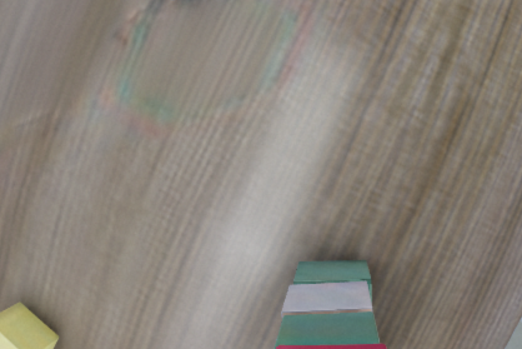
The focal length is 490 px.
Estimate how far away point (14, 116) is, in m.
0.210
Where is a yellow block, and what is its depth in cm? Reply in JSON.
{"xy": [10, 333], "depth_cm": 18.7}
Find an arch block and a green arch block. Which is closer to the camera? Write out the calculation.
Arch block: pixel (300, 298), depth: about 16.4 cm
Green arch block: pixel (310, 272), depth: about 19.3 cm
Depths: 16.4 < 19.3
Closer to the camera: arch block
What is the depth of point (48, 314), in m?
0.213
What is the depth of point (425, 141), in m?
0.210
